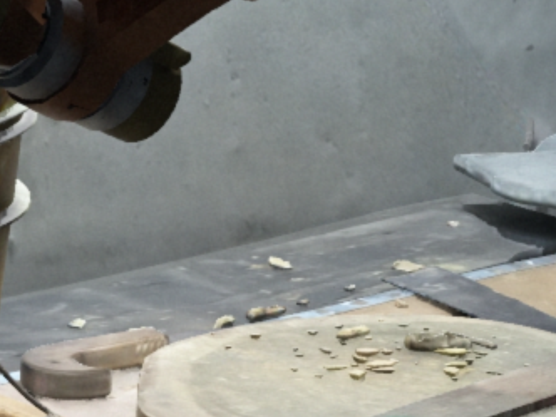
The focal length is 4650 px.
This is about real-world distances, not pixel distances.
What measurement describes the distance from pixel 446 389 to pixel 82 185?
47.9cm

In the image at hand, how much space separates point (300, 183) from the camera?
13.040 ft

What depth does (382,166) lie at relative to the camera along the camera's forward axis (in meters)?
4.049

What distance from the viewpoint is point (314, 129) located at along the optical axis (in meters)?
3.972

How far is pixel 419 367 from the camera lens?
11.407 ft

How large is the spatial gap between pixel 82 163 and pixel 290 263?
0.220 m

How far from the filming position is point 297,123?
395.5cm

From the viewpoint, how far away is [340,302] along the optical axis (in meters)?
3.785

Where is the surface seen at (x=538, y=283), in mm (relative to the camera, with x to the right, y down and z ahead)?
(215, 62, 3849)

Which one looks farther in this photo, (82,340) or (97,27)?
(82,340)

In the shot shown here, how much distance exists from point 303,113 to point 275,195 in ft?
0.243

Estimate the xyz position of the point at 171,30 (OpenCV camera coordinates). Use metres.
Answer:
(-0.058, -0.097, 2.557)

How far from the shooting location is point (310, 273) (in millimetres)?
3863

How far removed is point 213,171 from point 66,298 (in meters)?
0.210

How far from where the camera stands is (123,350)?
3.521 m
